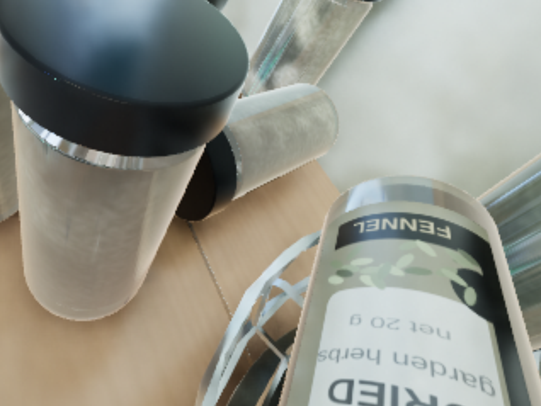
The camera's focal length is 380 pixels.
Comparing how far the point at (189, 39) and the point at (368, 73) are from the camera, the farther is the point at (368, 73).
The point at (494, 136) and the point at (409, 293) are 5 inches apart.
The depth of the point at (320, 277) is 3 inches.
